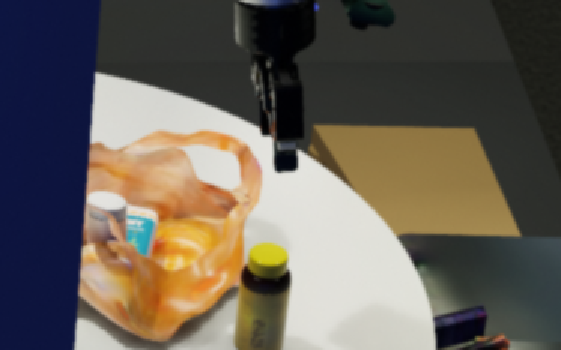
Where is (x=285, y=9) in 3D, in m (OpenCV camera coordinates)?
(0.004, -0.152, 3.130)

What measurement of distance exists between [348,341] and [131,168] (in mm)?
293

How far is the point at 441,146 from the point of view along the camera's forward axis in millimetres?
4842

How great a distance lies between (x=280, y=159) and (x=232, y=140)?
290 mm

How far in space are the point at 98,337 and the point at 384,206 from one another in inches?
54.89

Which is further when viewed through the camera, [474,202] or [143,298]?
[474,202]

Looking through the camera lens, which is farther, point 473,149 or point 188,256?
point 473,149

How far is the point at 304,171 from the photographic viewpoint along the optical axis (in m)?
3.630

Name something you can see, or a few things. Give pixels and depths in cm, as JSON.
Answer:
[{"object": "yellow bottle", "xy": [253, 320], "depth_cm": 331.7}]

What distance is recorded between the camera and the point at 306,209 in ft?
11.714

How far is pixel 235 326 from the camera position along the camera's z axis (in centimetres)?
334.4

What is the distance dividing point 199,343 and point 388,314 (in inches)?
8.01

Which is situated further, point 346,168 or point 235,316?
point 346,168

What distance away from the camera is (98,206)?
331.6 centimetres

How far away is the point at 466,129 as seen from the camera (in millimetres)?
4885

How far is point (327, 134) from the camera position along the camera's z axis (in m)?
4.840

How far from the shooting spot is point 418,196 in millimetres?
4731

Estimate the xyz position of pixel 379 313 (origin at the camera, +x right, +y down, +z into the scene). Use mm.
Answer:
(100, 139, 3429)
